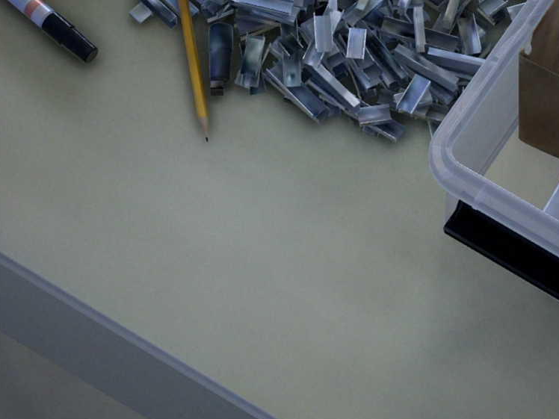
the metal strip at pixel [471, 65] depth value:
1.6 meters
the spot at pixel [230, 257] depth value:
1.5 meters
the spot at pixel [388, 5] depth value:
1.6 meters
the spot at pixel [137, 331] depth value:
1.5 meters
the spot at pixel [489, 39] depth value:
1.6 meters
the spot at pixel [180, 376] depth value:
1.7 meters
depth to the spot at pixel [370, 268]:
1.5 meters
